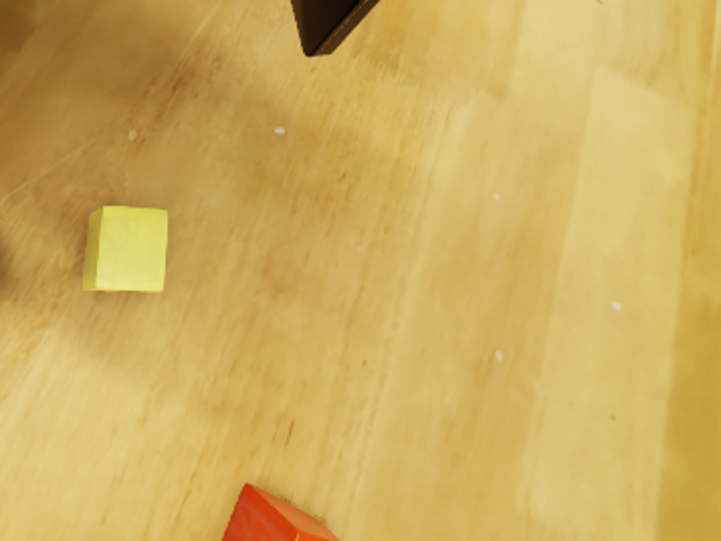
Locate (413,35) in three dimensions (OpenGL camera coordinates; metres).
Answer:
(0.027, 0.141, -0.292)

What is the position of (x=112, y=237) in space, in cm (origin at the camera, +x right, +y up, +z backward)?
(-10.1, 1.2, -18.2)

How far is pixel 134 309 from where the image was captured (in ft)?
0.690

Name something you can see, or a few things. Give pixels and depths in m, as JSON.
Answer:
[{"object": "yellow block", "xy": [136, 253], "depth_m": 0.187}]

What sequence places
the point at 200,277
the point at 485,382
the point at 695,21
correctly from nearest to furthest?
1. the point at 200,277
2. the point at 485,382
3. the point at 695,21

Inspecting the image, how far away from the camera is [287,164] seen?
0.250 meters

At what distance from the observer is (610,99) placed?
35.6 cm

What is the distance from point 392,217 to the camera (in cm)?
27.6

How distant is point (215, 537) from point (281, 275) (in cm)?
11.2

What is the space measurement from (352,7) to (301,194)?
161 mm

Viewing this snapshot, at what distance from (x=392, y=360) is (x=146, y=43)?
0.657 ft

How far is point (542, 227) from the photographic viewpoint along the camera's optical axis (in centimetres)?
32.0

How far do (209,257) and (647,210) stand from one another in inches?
10.57

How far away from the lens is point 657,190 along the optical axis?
36.3cm

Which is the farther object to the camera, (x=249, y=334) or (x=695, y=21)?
(x=695, y=21)

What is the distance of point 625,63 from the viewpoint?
14.42 inches

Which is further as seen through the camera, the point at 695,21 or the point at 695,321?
the point at 695,21

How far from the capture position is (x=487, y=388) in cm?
29.3
